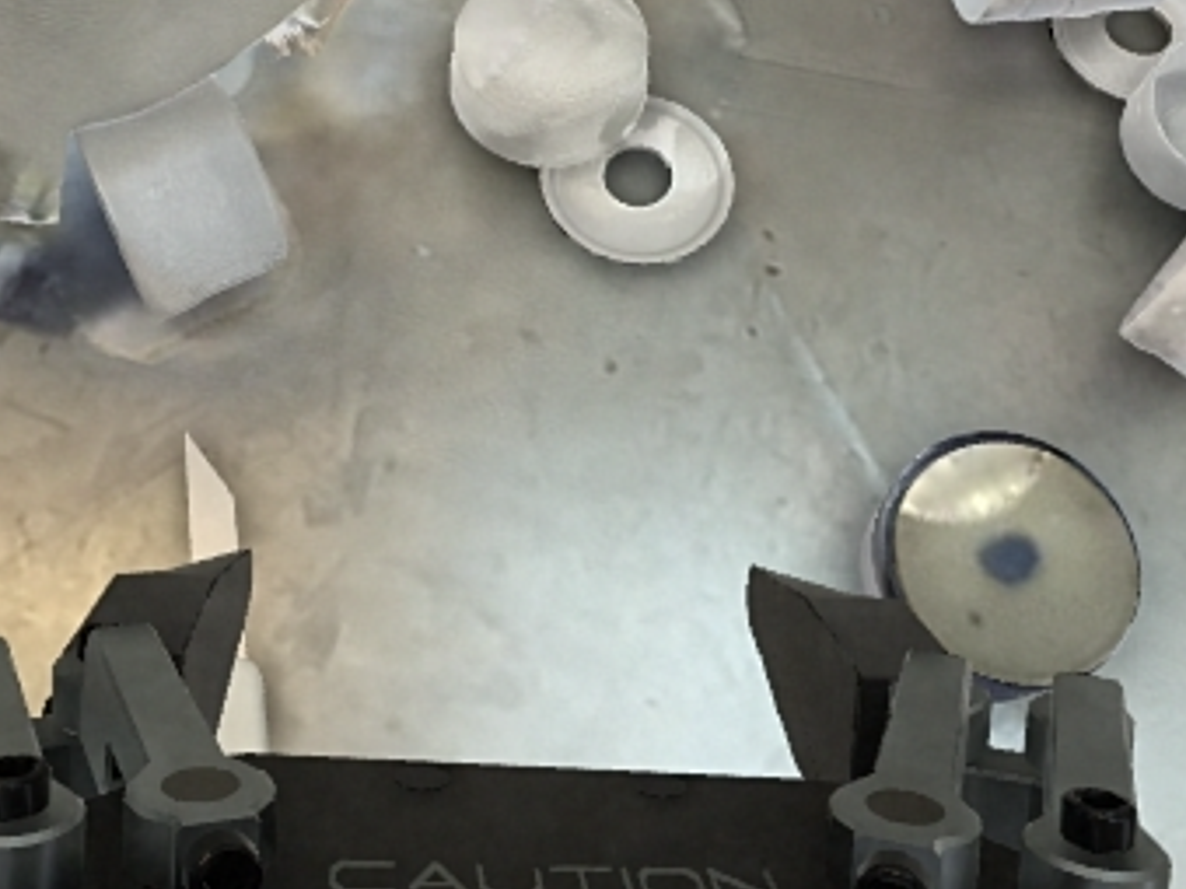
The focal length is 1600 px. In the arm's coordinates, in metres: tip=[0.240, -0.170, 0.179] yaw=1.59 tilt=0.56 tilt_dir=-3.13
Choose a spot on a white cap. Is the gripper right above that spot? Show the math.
White cap: pixel (190, 211)
Spot straight below the gripper: (465, 748)
Error right in the image ≈ -0.070 m
Error up in the image ≈ 0.114 m
Image right, in the arm's axes = (cos(yaw), sin(yaw)) = (cos(1.59), sin(1.59)) = (-0.019, 1.000)
Image up, in the arm's axes = (-sin(yaw), cos(yaw)) = (-1.000, -0.019)
Move = error right · image right + error up · image up = -0.070 · (-0.019, 1.000) + 0.114 · (-1.000, -0.019) = (-0.113, -0.072) m
Goal = tip + move = (0.240, -0.170) + (-0.113, -0.072) = (0.127, -0.242) m
Distance to move = √((-0.113)² + (-0.072)²) = 0.134 m
Lined up (within 0.02 m)? 0.134 ≥ 0.02, so no
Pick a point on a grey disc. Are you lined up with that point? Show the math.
Grey disc: pixel (1016, 586)
Spot straight below the gripper: (465, 748)
Error right in the image ≈ 0.127 m
Error up in the image ≈ 0.035 m
Image right, in the arm's axes = (cos(yaw), sin(yaw)) = (cos(1.59), sin(1.59)) = (-0.019, 1.000)
Image up, in the arm's axes = (-sin(yaw), cos(yaw)) = (-1.000, -0.019)
Move = error right · image right + error up · image up = 0.127 · (-0.019, 1.000) + 0.035 · (-1.000, -0.019) = (-0.037, 0.126) m
Goal = tip + move = (0.240, -0.170) + (-0.037, 0.126) = (0.203, -0.044) m
Distance to move = √((-0.037)² + 0.126²) = 0.131 m
Lined up (within 0.02 m)? 0.131 ≥ 0.02, so no
